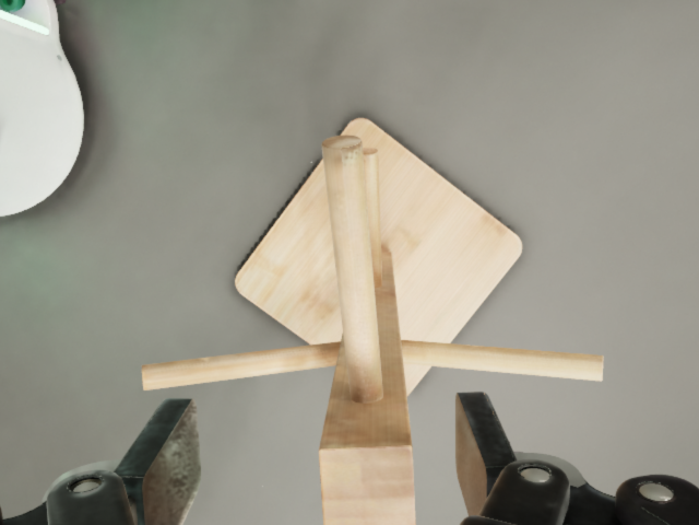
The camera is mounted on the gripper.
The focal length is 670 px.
1. Estimate the distance from the camera to the wooden mug rack at (392, 254).
Close to 49.3 cm.
2. Estimate how far the spot at pixel (328, 56) lies from the wooden mug rack at (392, 254) in the physical scene.
Estimated: 15.0 cm.
3. Is it more than 9.9 cm from the camera to the spot at pixel (358, 378)? Return a boolean.
True
4. I'd like the distance from the camera to the spot at pixel (59, 300).
Around 51.2 cm.
5. depth of the spot at pixel (328, 56)
48.1 cm.
6. Where along the depth axis is the spot at pixel (139, 427), counting from the camera?
Close to 52.7 cm.
7. Less than 100 cm from the camera: is that where the spot at pixel (115, 141) is? Return a boolean.
True
